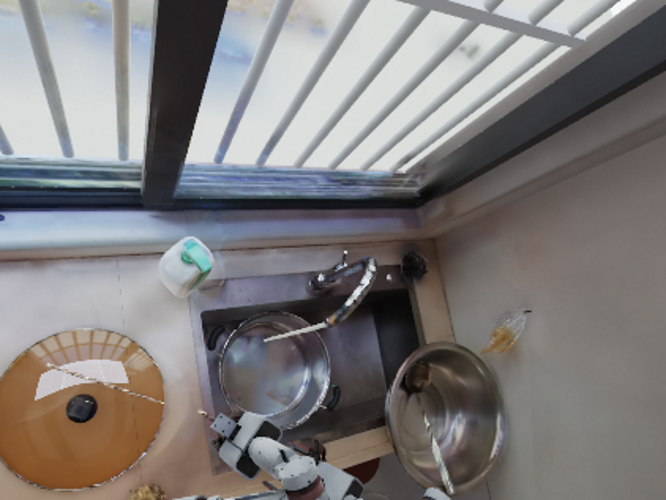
> Looking at this photo, is the brown glass pot lid at (52, 420) or the metal tap at (318, 286) farther from where the picture was taken?
the metal tap
> I want to know how far the brown glass pot lid at (52, 420) is from the spot at pixel (360, 470). Give it in centimetres. No need to be exact.
132 centimetres
> I'd like the distance from the camera to the spot at pixel (417, 384). Give it in centimetres. No need to be exact.
111 centimetres
> How much extra distance from the camera does the spot at pixel (360, 470) have compared with the white dish soap bottle at (190, 267) (centimetres)? No need to be exact.
90 centimetres
> I need the actual distance from the spot at pixel (251, 428) to the white dish soap bottle at (190, 267), not the on-screen one. Give it in centimetres. No need to be exact.
32 centimetres
> is the camera less than 70 centimetres away from the spot at pixel (246, 177)
no
> depth check: the spot at pixel (357, 382) vs the spot at pixel (251, 428), which is farther
the spot at pixel (357, 382)
> The spot at pixel (357, 384) is how far from the metal tap at (318, 286) (centimetres)? No need to be exact.
43 centimetres
